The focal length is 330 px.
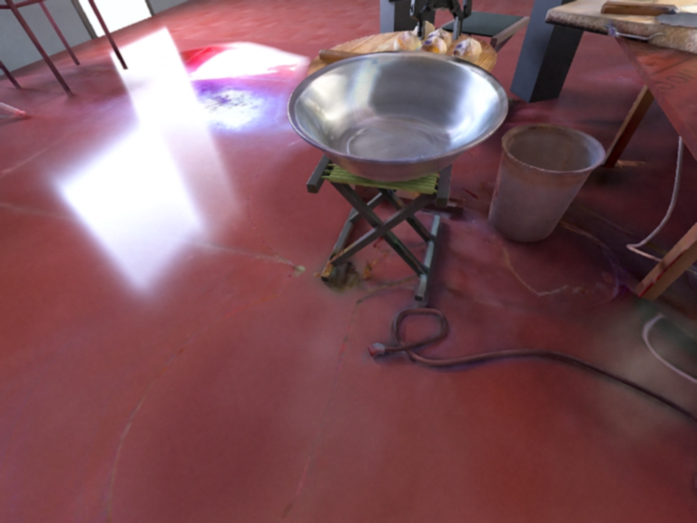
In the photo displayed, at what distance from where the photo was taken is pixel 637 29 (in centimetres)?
64.1

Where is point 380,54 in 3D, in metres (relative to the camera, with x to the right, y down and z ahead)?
(0.066, -0.425, 0.685)

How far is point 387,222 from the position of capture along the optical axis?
681 mm

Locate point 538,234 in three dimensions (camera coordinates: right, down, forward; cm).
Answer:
(48.3, -6.8, 84.5)

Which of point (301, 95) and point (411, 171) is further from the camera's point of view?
point (301, 95)

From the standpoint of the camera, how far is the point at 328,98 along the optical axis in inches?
26.34

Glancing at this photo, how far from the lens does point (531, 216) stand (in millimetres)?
800

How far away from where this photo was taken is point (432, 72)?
0.671 m

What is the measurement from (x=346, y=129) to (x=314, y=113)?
8.3 centimetres

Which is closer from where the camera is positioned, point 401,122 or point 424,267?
point 401,122

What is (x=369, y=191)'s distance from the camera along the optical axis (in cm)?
101.1

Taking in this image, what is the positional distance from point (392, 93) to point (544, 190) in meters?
0.394

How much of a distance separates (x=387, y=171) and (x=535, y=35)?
1.246 meters

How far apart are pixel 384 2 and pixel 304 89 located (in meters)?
0.737

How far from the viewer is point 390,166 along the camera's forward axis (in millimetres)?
503

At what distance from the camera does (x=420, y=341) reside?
682mm

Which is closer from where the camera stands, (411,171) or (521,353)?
(411,171)
